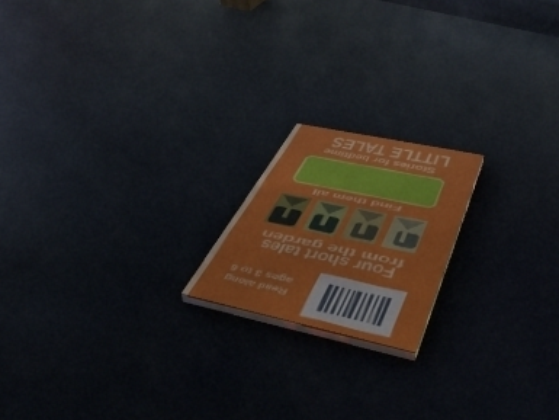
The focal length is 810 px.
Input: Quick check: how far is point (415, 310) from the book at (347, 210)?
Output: Approx. 9.7 cm
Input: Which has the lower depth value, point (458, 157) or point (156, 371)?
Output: Point (156, 371)
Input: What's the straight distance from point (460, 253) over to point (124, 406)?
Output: Approx. 22.1 cm
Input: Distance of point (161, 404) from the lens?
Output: Approx. 41.7 cm
